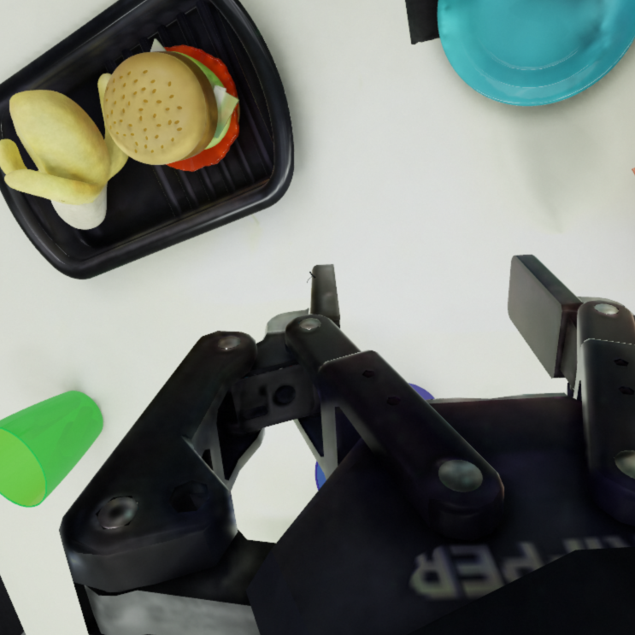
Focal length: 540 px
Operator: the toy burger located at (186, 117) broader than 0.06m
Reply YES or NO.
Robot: YES
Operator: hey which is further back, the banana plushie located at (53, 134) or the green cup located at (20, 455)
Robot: the green cup
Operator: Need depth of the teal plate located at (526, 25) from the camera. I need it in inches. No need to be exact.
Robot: ~11in
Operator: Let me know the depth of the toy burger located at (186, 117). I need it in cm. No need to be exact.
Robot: ~31cm
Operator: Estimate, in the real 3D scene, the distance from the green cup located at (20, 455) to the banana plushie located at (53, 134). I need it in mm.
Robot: ~319mm
